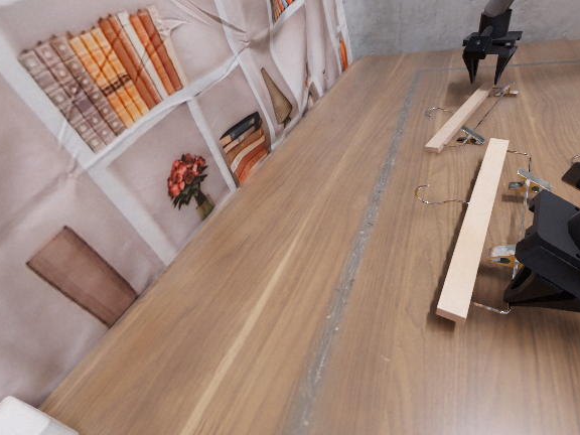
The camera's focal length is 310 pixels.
Of pixel (476, 367) and the wooden hanger near (484, 91), the one farther from the camera is the wooden hanger near (484, 91).
In camera coordinates, pixel (334, 302) has a depth of 14.8 in.
Pixel (153, 210) appears at a camera distance of 18.1 in.
From the viewpoint, pixel (467, 65) is farther than pixel (546, 139) by approximately 6.0 in.
In this image, the depth of pixel (568, 357) is roughly 10.6 in.
From where the picture was taken, pixel (518, 424) is about 9.6 in away.
